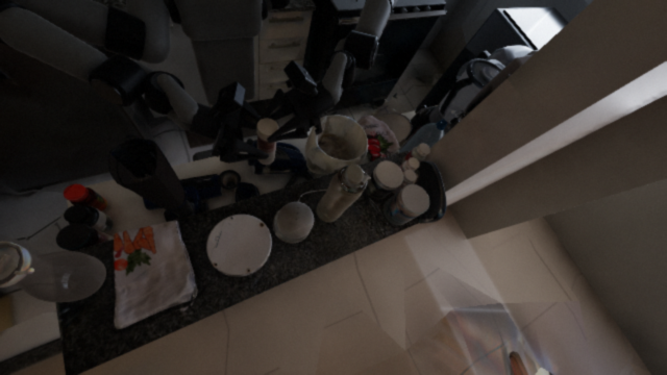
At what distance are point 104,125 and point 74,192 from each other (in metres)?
0.799

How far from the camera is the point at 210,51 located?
733 millimetres

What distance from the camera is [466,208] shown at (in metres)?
2.023

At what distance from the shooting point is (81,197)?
68.7 centimetres

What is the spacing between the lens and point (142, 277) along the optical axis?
60.7 centimetres

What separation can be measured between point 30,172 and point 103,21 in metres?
1.412

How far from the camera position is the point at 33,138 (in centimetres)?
118.0

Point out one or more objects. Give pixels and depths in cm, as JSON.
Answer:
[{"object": "clear bottle", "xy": [54, 277], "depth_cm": 46.0}, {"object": "folded white towel", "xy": [162, 253], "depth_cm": 62.9}, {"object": "beige thermos bottle", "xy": [334, 204], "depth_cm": 64.8}]

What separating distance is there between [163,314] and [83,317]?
15.2 centimetres

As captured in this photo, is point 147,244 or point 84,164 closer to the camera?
point 147,244

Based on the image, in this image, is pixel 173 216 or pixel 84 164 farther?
pixel 84 164

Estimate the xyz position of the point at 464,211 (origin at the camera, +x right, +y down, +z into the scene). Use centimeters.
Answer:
(102.8, 19.2, 205.0)

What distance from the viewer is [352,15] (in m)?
1.359

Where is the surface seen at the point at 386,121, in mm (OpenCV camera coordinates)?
(238, -299, 1180)

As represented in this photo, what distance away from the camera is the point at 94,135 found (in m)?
1.306

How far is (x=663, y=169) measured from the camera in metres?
1.074

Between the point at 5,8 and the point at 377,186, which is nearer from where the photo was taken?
the point at 5,8

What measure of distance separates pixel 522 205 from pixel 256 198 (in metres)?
1.653
